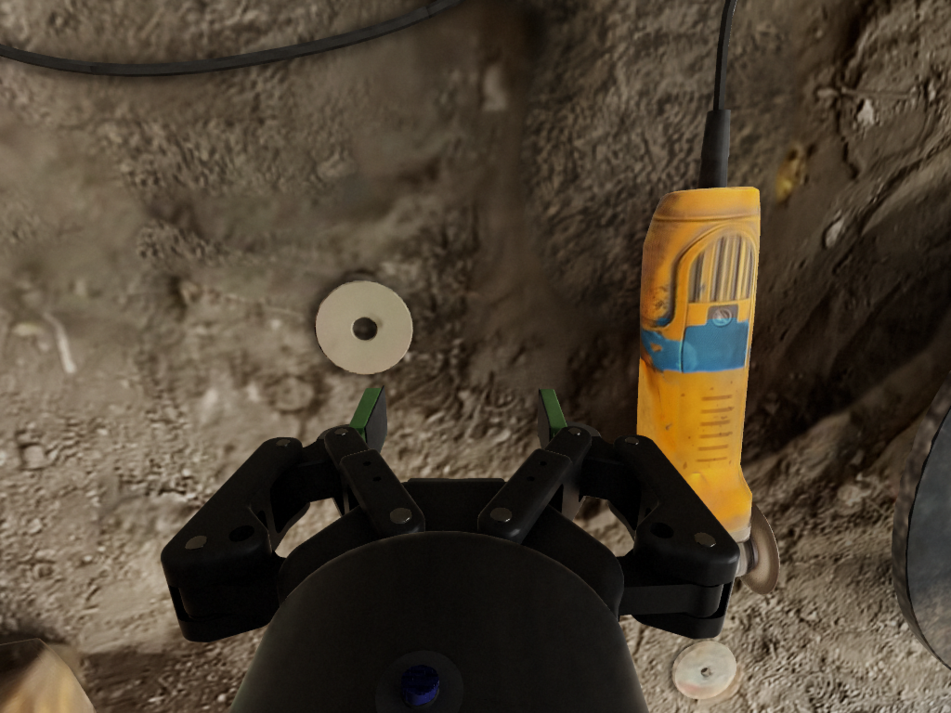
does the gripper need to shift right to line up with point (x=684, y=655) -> Yes.
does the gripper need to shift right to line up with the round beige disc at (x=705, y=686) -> Yes.
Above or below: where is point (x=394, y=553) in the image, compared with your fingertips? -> Below.
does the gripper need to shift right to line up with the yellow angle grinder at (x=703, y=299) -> Yes.
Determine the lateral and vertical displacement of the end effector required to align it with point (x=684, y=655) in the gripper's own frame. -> Right: 0.184 m, down: 0.283 m.
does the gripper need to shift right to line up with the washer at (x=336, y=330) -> No.
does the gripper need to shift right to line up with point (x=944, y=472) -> Yes.
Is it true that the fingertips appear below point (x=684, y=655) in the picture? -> No.
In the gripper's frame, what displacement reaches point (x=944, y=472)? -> Right: 0.270 m, down: 0.057 m, forward: 0.030 m.
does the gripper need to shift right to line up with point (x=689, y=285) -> Yes.
